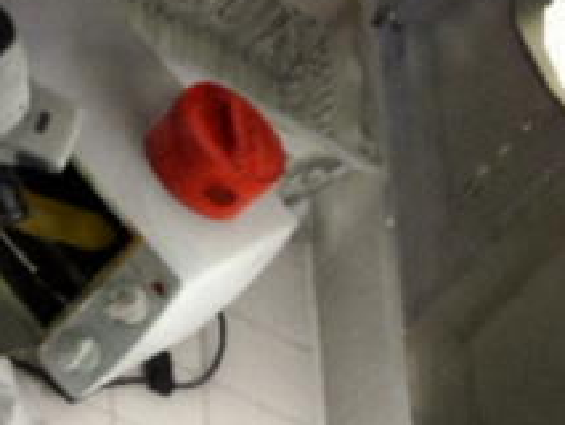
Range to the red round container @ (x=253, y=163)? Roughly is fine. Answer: 448 centimeters.
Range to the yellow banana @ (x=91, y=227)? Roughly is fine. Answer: 453 centimeters.
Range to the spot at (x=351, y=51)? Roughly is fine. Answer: 496 centimeters.
